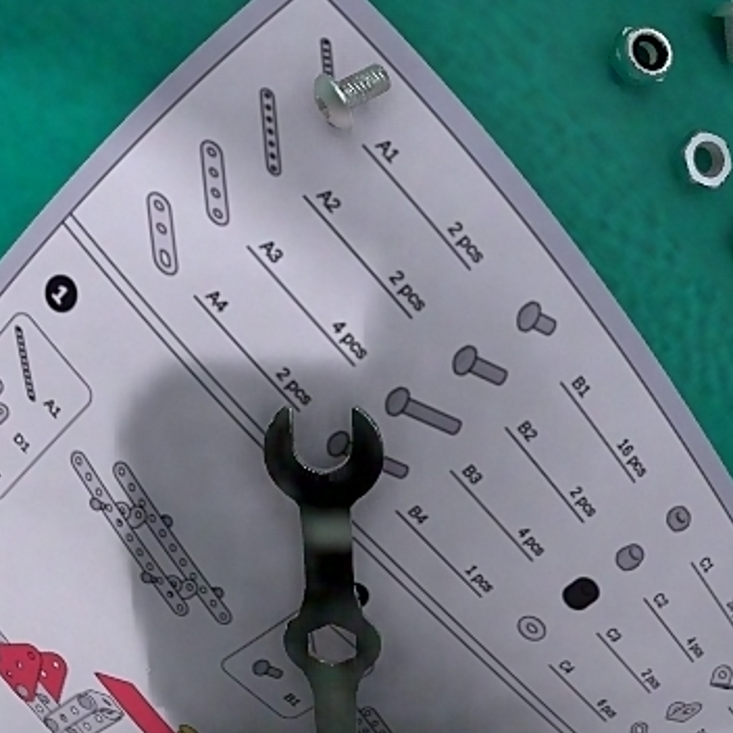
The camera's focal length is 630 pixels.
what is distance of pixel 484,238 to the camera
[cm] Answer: Approximately 6.9 centimetres
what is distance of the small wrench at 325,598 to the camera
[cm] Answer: Approximately 8.0 centimetres
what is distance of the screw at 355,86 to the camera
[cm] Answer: Approximately 6.1 centimetres
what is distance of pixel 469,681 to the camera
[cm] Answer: Approximately 8.6 centimetres
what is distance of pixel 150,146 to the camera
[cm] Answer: Approximately 6.7 centimetres
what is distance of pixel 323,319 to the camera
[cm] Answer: Approximately 7.2 centimetres
